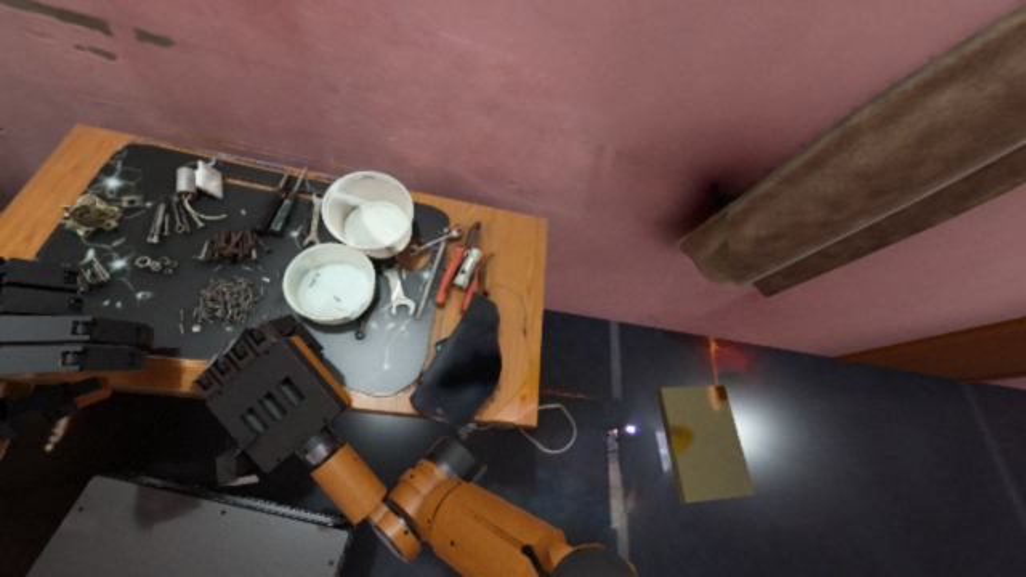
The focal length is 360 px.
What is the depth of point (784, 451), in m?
1.590
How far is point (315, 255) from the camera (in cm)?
64.4
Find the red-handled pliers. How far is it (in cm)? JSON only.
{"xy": [443, 290], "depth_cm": 69.4}
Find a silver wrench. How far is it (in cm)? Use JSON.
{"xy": [391, 274], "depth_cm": 69.1}
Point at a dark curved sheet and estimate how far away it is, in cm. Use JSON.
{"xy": [462, 353], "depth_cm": 62.6}
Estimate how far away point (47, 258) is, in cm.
56.9
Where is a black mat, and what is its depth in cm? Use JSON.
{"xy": [141, 300], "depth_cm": 58.2}
